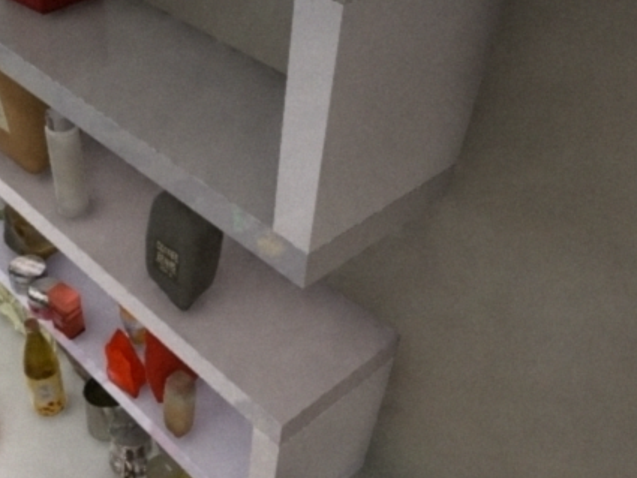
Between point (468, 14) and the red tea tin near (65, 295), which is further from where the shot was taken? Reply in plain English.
From the camera's viewpoint, the farther of the red tea tin near (65, 295) and point (468, 14) is the red tea tin near (65, 295).
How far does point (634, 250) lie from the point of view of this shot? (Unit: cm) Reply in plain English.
Point (634, 250) sits 62 cm from the camera.
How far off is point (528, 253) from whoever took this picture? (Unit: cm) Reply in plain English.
The depth of point (528, 253) is 69 cm.
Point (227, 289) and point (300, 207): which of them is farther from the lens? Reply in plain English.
Measured from the camera, the farther of point (227, 289) and point (300, 207) is point (227, 289).
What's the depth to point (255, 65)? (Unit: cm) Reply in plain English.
The scene depth at point (255, 65) is 82 cm.
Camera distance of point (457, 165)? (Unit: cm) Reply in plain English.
Point (457, 165) sits 71 cm from the camera.
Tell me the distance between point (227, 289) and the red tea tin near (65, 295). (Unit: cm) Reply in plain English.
The 3D distance between point (227, 289) and the red tea tin near (65, 295) comes to 32 cm.
